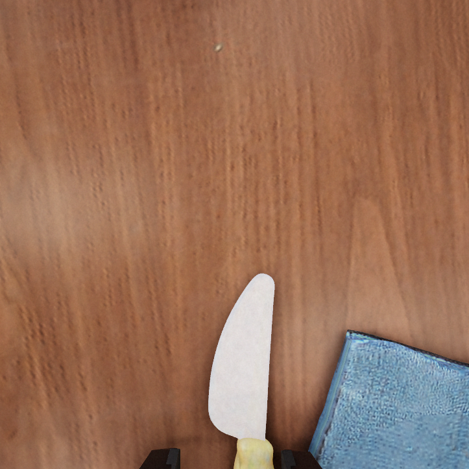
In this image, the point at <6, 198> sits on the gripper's left.
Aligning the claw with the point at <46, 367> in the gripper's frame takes eight centimetres left and four centimetres up.
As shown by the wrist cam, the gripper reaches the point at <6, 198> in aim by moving up.
